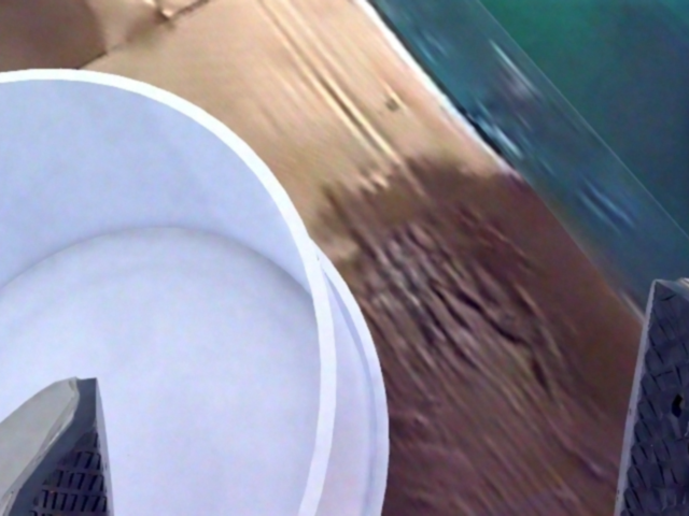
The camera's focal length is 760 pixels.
distance camera to pixel x=362, y=342 - 20.8 centimeters
Euclidean pixel x=247, y=176–pixel x=43, y=355 - 11.5 centimeters
d(pixel x=661, y=132, pixel x=397, y=482) - 19.7 centimeters
